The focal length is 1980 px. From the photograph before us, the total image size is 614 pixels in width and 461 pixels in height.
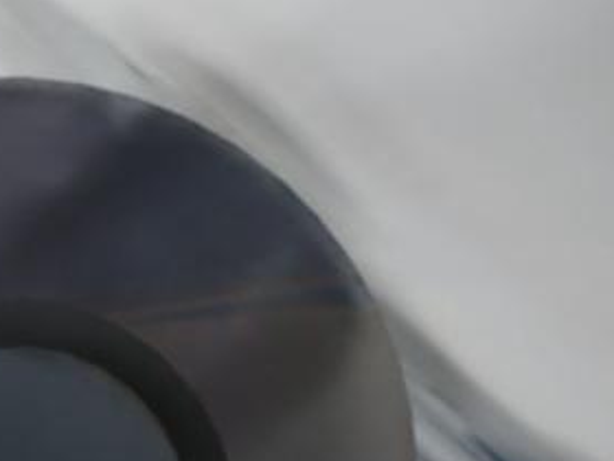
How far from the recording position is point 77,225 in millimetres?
308

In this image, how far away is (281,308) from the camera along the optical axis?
0.31 meters

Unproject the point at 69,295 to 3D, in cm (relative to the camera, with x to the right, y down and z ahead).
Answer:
(-3.7, 1.0, 30.8)

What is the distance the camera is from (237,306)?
1.022 ft

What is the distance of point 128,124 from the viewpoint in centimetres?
30.7

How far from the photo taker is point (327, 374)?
31.4 cm

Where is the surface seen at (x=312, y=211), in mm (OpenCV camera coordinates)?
(1, -3, 311)

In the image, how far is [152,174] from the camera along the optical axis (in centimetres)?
30.9

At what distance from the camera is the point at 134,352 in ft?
0.82

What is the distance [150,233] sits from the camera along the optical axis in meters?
0.31

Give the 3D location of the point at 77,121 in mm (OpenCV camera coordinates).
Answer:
(-36, -17, 307)

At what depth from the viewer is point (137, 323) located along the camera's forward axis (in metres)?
0.31
